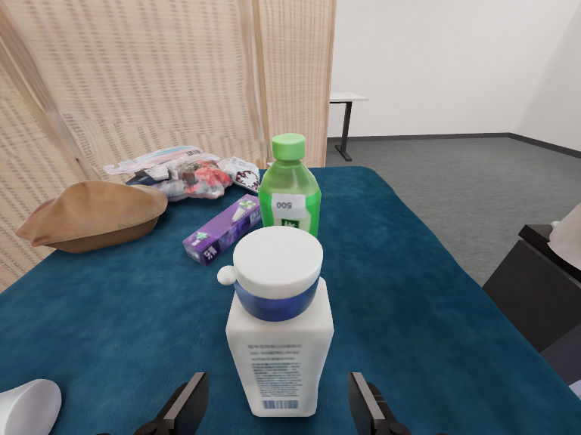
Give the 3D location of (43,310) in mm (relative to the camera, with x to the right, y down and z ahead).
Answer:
(-336, 126, 296)

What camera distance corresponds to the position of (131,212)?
36.5 cm

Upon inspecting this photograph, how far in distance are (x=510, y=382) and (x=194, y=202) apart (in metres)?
0.59

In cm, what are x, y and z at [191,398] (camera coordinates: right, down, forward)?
(-5.0, 9.1, 10.9)

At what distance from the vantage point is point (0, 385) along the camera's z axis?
0.23m

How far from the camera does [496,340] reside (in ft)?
0.85

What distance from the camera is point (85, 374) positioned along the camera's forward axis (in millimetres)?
232

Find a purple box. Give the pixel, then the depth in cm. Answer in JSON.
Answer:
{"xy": [210, 244], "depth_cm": 35.2}

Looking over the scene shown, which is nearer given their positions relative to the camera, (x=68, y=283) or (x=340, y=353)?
(x=340, y=353)

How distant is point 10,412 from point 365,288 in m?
0.36

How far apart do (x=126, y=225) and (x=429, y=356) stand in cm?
46.9

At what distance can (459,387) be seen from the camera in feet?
0.72

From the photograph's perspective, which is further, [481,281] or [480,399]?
[481,281]

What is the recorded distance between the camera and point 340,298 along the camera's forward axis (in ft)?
1.01

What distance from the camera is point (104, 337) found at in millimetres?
265

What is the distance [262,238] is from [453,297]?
327 millimetres

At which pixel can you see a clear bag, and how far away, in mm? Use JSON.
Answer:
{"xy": [203, 182], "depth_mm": 459}

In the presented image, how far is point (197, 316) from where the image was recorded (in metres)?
0.29

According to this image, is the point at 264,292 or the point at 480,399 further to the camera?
the point at 480,399
